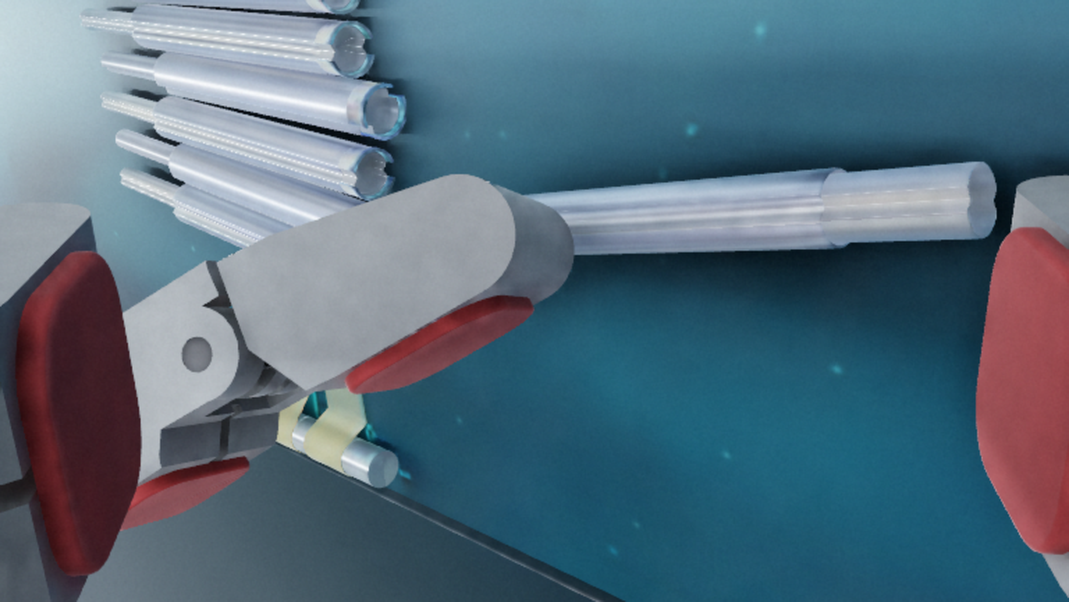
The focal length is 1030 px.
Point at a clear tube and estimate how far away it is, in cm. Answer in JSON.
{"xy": [955, 197], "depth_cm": 13.8}
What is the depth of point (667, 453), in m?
0.205
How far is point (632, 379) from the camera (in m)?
0.206
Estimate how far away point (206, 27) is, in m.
0.258
